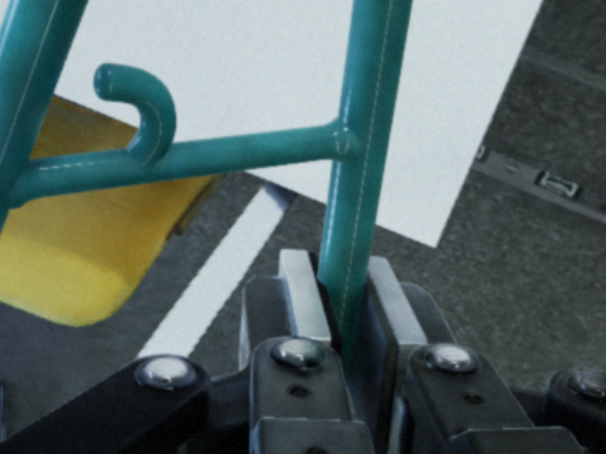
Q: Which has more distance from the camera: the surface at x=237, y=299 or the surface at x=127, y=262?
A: The surface at x=237, y=299.
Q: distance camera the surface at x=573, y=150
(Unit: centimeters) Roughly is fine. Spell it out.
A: One hundred thirty-four centimetres.
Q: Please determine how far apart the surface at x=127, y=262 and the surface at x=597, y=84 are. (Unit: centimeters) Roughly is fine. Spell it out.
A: Seventy-nine centimetres.
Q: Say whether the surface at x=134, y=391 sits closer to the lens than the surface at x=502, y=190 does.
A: Yes.
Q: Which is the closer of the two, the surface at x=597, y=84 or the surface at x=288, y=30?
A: The surface at x=288, y=30.
